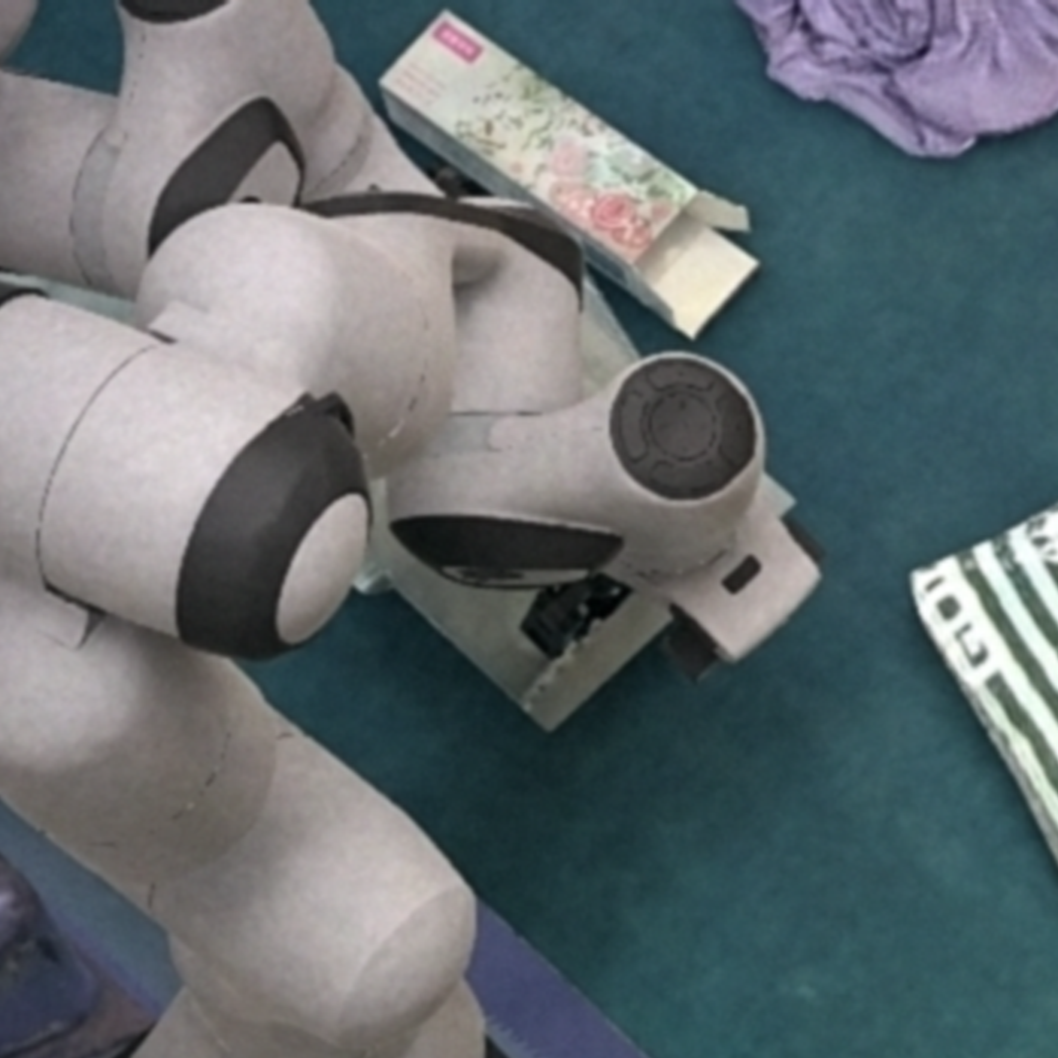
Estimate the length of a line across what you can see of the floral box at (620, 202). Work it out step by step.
True size ≈ 22.8 cm
Endpoints: (409, 48), (739, 290)
Size in the image = sqrt((739 - 409)^2 + (290 - 48)^2) = 409 px
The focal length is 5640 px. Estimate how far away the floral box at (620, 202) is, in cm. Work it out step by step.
Distance = focal length * true size / size in the image = 5640 * 22.8 / 409 = 314.4 cm
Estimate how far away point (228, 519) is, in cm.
224.9
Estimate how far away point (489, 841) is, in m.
2.976
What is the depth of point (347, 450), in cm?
229.2
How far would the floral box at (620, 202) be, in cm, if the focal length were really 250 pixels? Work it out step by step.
Distance = focal length * true size / size in the image = 250 * 22.8 / 409 = 13.9 cm
